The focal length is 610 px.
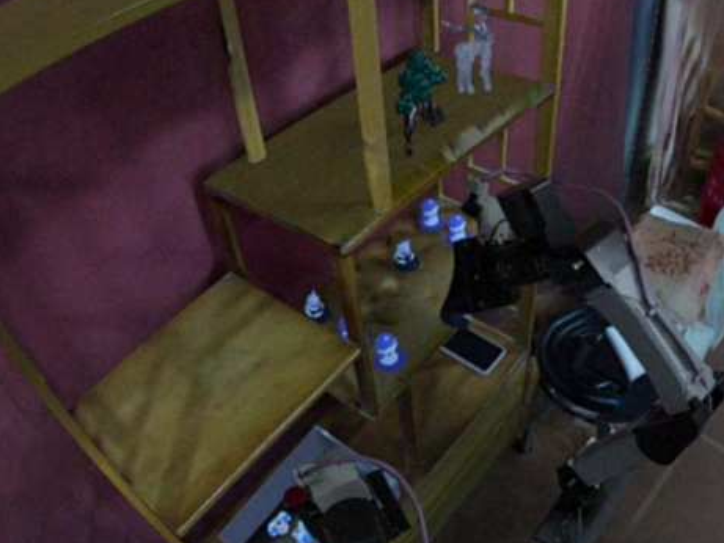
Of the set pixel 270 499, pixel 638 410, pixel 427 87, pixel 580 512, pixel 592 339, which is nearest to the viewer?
pixel 427 87

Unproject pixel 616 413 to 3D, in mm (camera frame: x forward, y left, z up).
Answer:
(1210, -548, -304)

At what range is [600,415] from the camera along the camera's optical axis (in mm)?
1218

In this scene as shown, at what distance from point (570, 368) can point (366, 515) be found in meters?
0.89

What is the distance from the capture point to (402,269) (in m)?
1.03

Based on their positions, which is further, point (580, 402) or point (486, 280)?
point (580, 402)

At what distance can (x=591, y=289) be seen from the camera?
2.138ft

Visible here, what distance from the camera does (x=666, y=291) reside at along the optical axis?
148.3 cm

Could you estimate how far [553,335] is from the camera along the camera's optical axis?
4.573ft

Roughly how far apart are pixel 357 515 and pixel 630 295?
0.38 meters

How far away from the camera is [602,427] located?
1402 millimetres

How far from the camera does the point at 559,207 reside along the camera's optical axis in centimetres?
69.5

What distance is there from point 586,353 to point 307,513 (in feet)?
2.94

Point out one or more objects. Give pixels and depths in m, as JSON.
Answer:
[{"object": "deer figurine", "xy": [479, 41], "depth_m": 0.798}, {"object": "teal figurine", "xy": [426, 107], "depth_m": 0.730}]

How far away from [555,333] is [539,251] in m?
0.74

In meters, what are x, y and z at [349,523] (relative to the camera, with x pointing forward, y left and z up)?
(0.572, 0.017, -0.250)

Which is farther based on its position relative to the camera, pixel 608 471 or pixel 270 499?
pixel 270 499

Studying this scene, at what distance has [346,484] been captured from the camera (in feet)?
2.14
